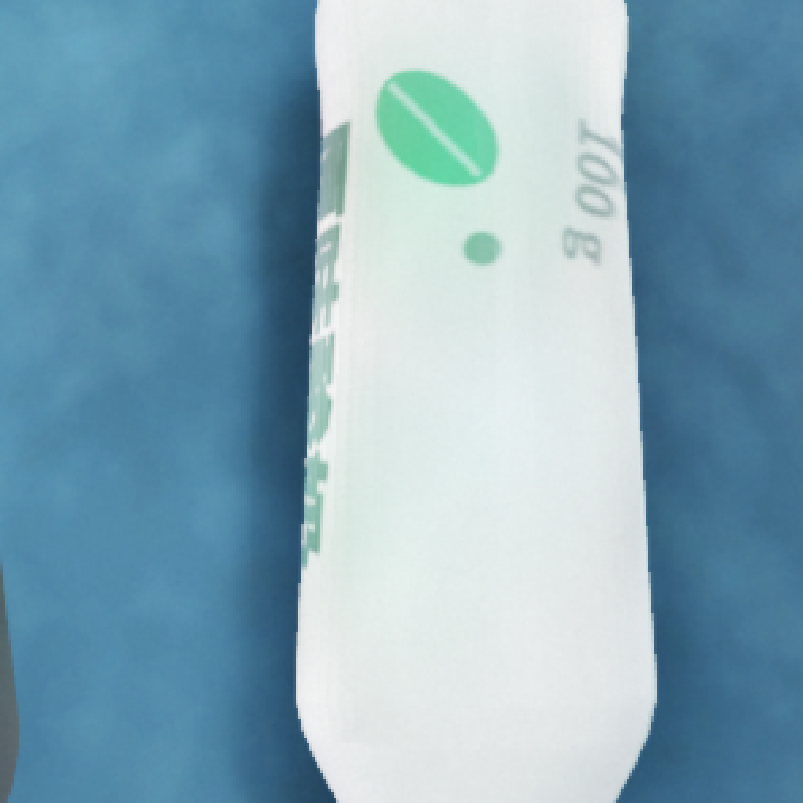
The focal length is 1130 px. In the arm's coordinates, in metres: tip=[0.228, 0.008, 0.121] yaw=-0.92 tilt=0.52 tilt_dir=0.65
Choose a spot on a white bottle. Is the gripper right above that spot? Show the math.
White bottle: pixel (435, 611)
Spot straight below the gripper: (483, 634)
Error right in the picture: about -0.005 m
Error up in the picture: about 0.003 m
Picture right, in the arm's axes = (cos(yaw), sin(yaw)) = (cos(-0.92), sin(-0.92)) = (0.606, -0.796)
Picture up, in the arm's axes = (-sin(yaw), cos(yaw)) = (0.796, 0.606)
Move = error right * picture right + error up * picture up = -0.005 * (0.606, -0.796) + 0.003 * (0.796, 0.606) = (-0.001, 0.006) m
New position = tip + move = (0.228, 0.008) + (-0.001, 0.006) = (0.227, 0.014) m
Length of the move = sqrt((-0.001)^2 + 0.006^2) = 0.006 m
Lined up (within 0.02 m)? 0.006 < 0.02, so yes
